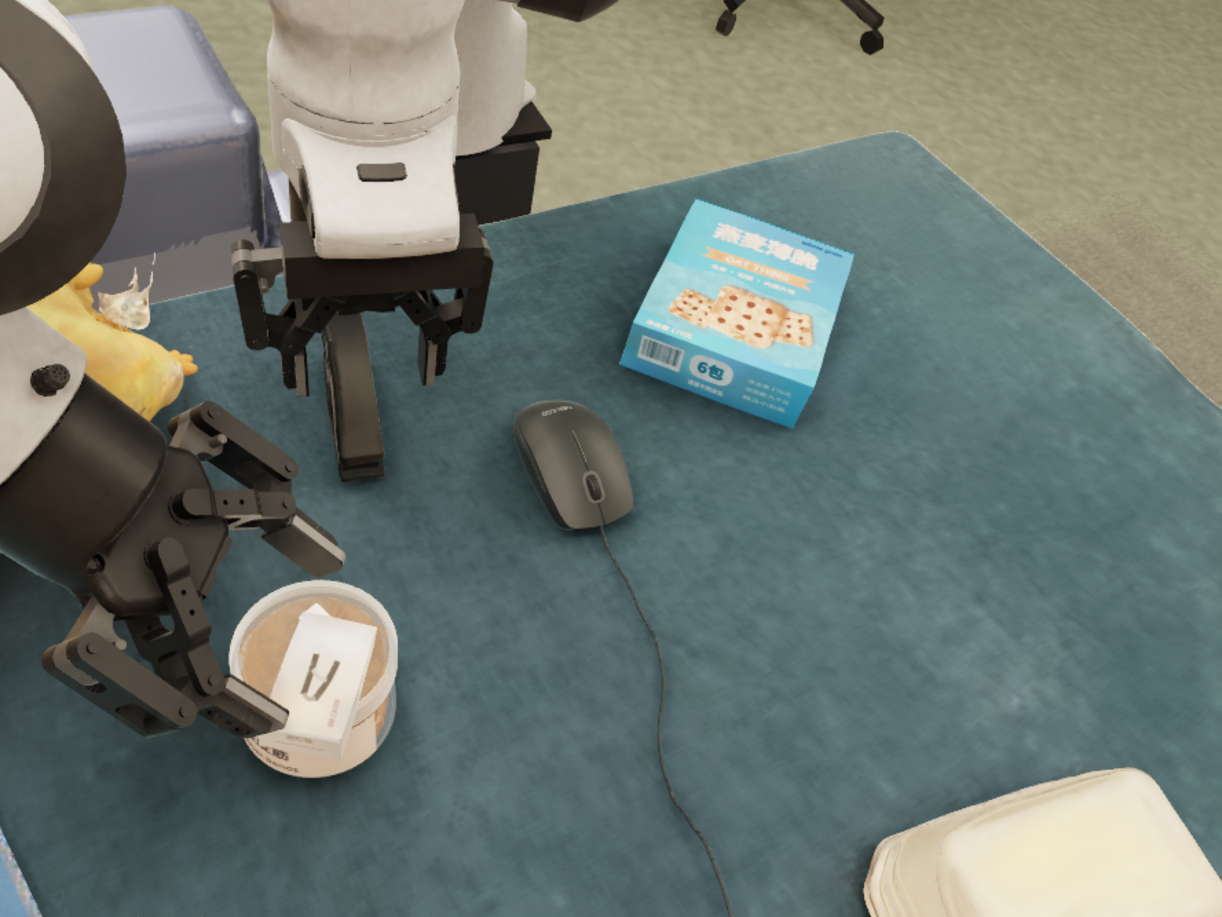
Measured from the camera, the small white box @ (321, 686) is 54.3 cm away.
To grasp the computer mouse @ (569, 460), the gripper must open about 6.2 cm.
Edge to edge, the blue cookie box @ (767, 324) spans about 13.4 cm.
